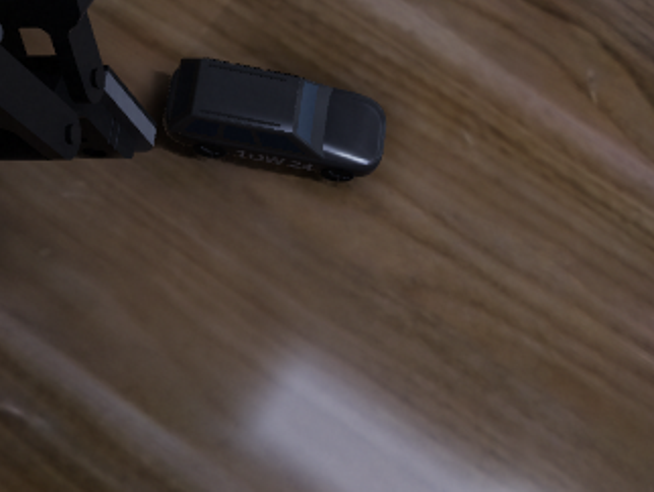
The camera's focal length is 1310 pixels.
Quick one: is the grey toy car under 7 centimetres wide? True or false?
true

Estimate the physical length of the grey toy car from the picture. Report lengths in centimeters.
Along its longest axis, the grey toy car measures 7.3 centimetres.

